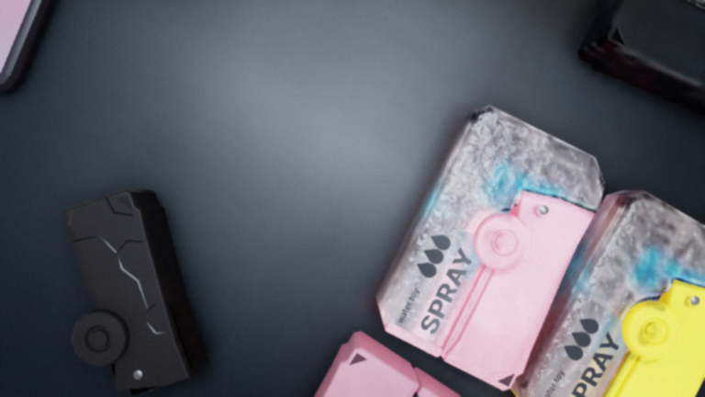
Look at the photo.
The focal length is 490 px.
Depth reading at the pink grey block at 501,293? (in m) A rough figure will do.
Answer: 0.18 m.
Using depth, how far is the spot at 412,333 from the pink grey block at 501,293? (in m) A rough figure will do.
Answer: 0.04 m.
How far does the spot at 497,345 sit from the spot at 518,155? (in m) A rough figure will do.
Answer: 0.07 m.
